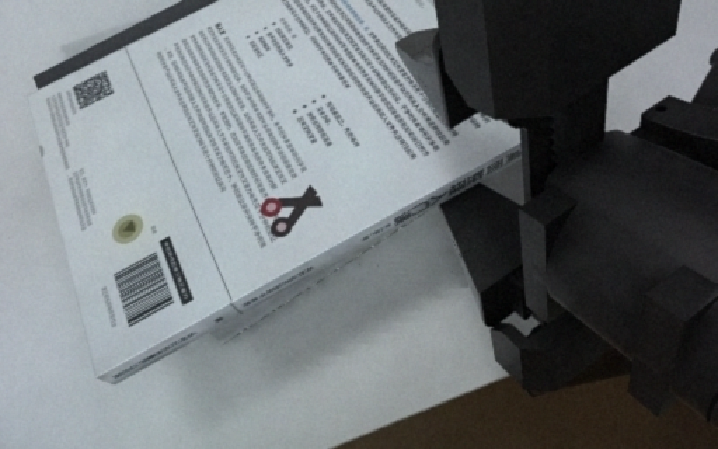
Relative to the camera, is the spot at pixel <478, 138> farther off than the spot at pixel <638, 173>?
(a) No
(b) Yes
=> b
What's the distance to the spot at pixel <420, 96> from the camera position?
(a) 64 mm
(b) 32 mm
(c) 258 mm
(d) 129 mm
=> c
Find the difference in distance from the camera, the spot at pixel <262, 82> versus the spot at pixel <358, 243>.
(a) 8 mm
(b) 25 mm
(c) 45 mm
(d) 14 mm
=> c
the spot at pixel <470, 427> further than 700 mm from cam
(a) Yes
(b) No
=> a
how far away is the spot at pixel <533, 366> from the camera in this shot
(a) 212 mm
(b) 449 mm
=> a
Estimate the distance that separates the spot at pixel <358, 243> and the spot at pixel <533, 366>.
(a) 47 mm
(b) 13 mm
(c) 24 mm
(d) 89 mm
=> d
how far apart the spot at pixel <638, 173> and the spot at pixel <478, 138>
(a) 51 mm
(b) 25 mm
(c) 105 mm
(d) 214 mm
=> c
